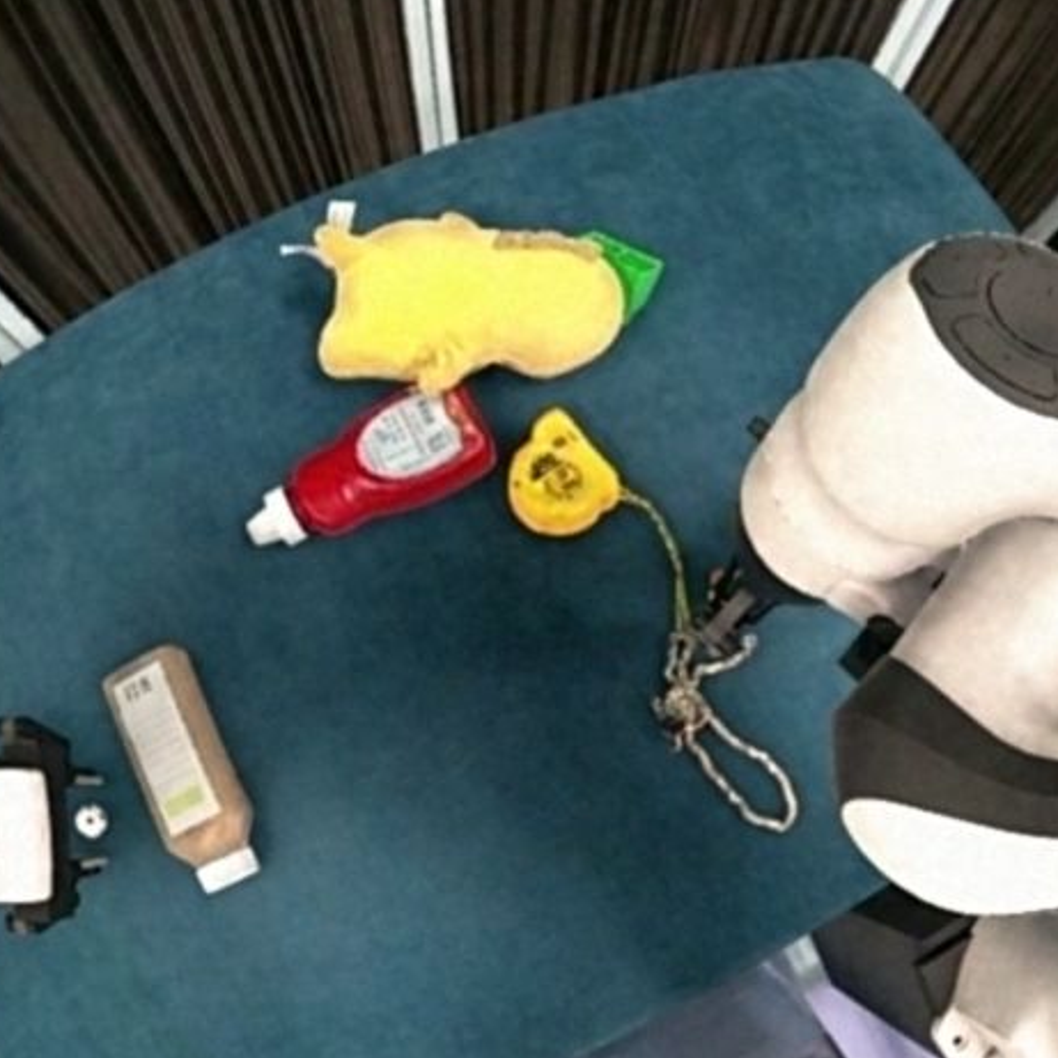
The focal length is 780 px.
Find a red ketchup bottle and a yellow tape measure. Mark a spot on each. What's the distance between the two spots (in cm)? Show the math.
Red ketchup bottle: pixel (416, 450), depth ~ 49.1 cm
Yellow tape measure: pixel (551, 496), depth ~ 50.5 cm
Gap across the image ~ 9.3 cm
Depth gap = 50.5 - 49.1 = 1.4 cm
Total distance = sqrt(gap across the image**2 + depth gap**2) = sqrt(9.3**2 + 1.4**2) = 9.4 cm
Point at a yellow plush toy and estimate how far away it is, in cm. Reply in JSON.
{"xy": [529, 313], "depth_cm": 46.4}
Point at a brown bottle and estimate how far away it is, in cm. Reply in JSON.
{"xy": [170, 776], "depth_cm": 45.2}
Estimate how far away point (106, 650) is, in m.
0.502
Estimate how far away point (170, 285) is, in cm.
55.7
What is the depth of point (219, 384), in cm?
54.3
